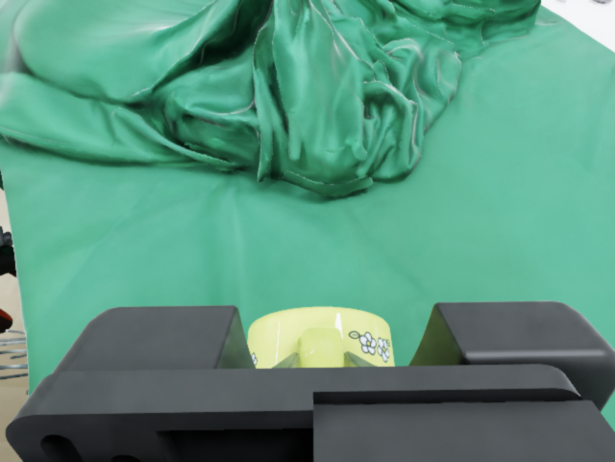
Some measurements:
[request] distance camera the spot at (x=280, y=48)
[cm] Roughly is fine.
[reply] About 27cm.
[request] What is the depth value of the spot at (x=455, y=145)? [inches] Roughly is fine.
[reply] Roughly 15in from the viewpoint.
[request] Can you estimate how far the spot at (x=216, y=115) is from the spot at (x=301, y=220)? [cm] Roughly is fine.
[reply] Close to 11cm.
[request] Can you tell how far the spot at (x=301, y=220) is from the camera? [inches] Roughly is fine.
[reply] Its depth is about 12in.
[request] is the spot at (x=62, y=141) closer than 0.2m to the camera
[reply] Nope
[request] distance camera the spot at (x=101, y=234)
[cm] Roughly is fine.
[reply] It's 31cm away.
